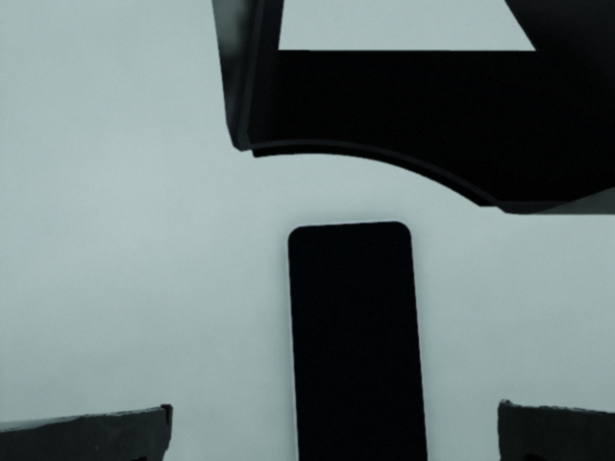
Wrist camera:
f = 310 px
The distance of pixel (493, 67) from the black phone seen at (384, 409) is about 18.0 cm.
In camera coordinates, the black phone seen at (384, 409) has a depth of 16.3 cm.
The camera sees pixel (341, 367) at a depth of 16.5 cm.
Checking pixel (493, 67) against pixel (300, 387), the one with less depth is pixel (493, 67).
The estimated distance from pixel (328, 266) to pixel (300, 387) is 6.6 cm.
